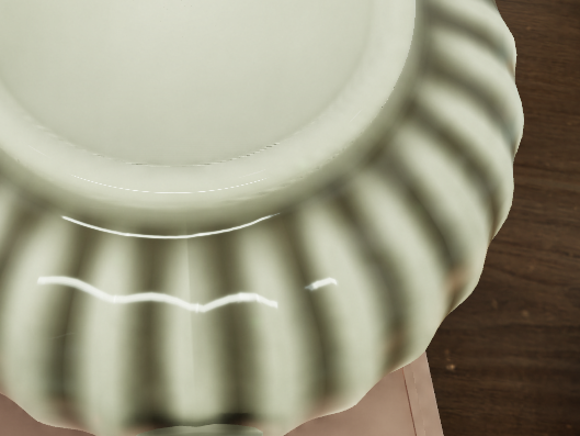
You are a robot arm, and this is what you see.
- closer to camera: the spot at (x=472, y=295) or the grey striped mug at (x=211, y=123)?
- It's the grey striped mug at (x=211, y=123).
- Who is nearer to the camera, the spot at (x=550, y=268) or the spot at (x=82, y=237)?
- The nearer one is the spot at (x=82, y=237).
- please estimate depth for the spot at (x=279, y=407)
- Maybe 7.4 centimeters.
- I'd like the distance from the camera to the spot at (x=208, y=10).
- 7.6 centimeters.
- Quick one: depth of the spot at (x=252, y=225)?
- Depth: 6.7 centimeters.
